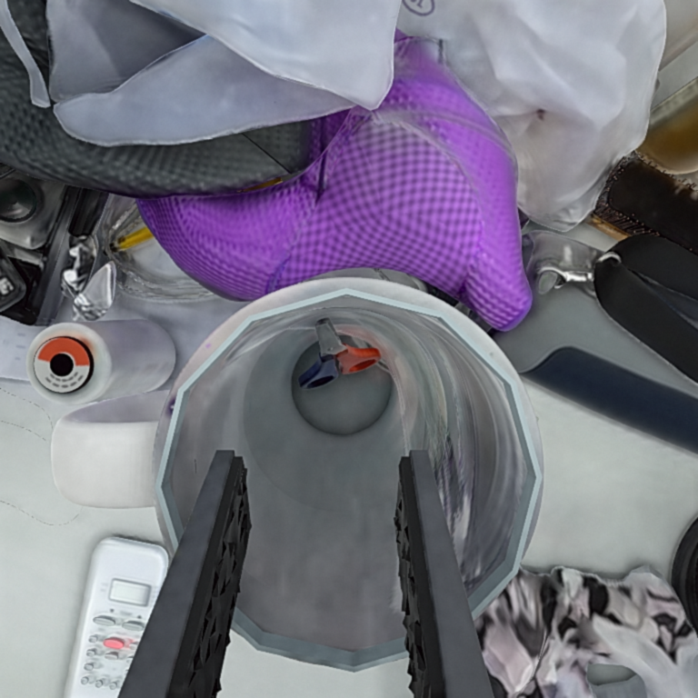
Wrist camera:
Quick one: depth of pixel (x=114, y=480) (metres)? 0.155 metres
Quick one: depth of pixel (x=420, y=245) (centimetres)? 27.2 centimetres
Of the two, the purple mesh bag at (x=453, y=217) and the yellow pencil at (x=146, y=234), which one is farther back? the yellow pencil
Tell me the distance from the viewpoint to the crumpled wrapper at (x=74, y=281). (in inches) 13.3 inches
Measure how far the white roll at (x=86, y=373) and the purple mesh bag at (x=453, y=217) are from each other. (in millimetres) 197 millimetres
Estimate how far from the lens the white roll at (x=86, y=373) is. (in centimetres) 27.3 centimetres
